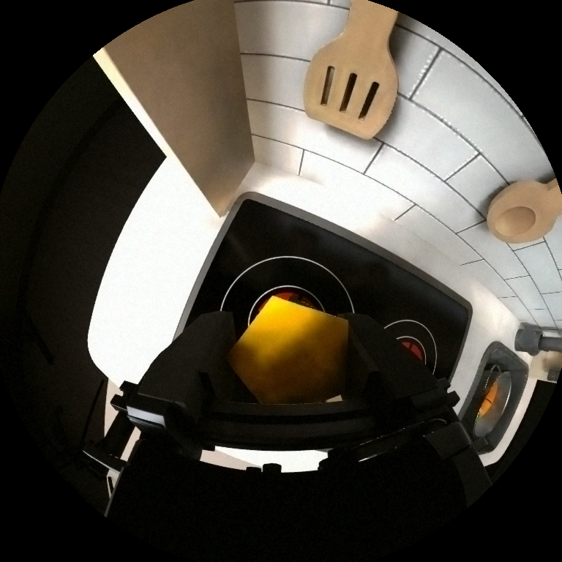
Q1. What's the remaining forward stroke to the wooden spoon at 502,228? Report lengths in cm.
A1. 1.0

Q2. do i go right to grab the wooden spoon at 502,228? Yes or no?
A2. Yes

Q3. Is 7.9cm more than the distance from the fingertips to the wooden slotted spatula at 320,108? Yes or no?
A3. No

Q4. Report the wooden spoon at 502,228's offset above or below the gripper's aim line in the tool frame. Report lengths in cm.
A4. 5.4 up

